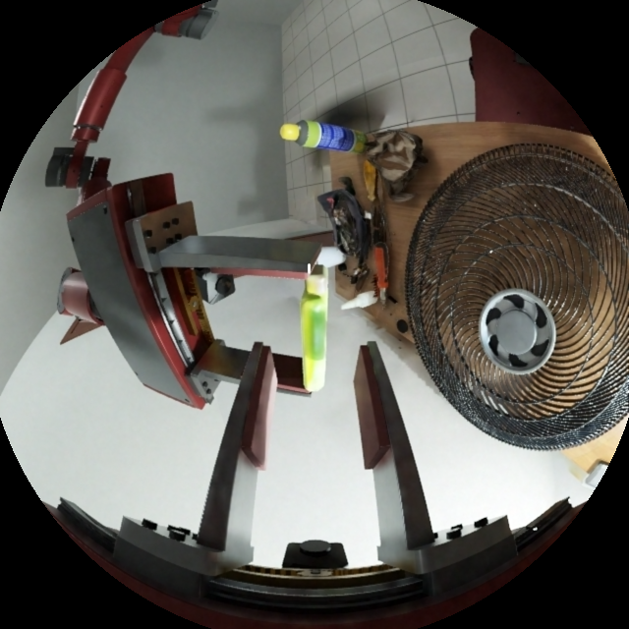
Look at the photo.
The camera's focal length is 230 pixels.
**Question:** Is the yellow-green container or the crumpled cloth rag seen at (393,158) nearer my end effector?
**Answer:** The yellow-green container

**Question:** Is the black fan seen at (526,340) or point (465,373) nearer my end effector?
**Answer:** The black fan seen at (526,340)

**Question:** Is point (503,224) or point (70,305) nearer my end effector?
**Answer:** Point (70,305)

